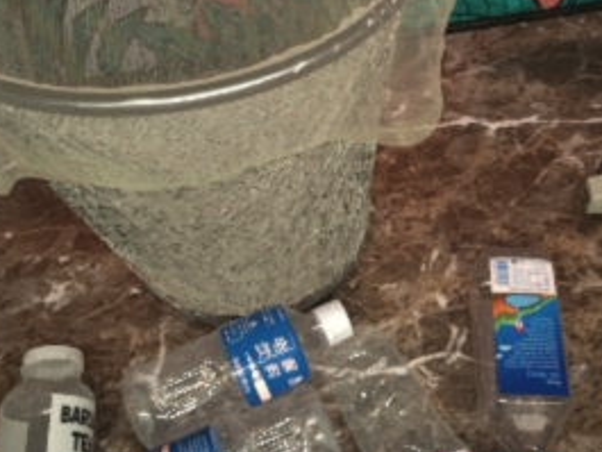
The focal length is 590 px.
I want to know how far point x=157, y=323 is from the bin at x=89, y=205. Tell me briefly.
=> I get 18.5 centimeters.
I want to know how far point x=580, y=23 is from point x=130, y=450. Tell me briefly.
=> I get 64.4 centimeters.
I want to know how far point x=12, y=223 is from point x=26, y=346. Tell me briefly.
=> I get 12.7 centimeters.
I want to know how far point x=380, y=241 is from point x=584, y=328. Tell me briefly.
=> I get 18.9 centimeters.
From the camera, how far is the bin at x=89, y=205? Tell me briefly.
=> Somewhere near 35.0 centimeters.
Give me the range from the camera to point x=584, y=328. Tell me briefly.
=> Looks like 46.3 centimeters.
